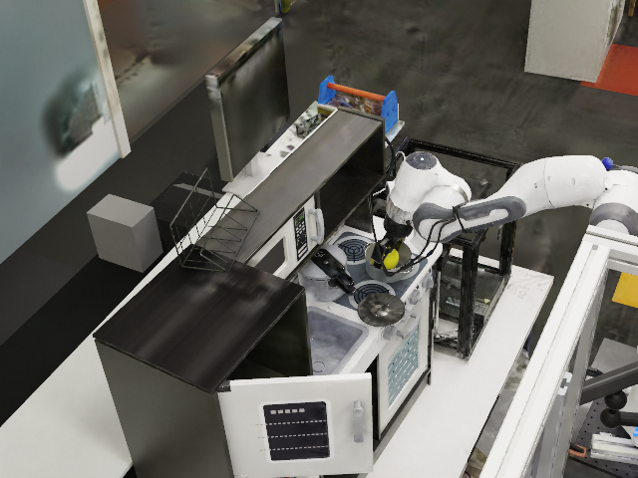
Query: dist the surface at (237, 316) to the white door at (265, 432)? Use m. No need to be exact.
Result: 0.2 m.
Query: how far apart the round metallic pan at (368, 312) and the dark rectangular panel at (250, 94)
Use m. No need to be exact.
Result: 0.7 m.
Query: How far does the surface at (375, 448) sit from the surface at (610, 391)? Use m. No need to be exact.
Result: 1.0 m.
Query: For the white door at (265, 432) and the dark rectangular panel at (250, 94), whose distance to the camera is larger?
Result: The dark rectangular panel.
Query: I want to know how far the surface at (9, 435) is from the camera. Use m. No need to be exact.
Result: 2.0 m.
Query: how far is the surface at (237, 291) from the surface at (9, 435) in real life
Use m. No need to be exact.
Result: 0.7 m.
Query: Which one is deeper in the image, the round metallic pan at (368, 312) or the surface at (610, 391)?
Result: The round metallic pan at (368, 312).
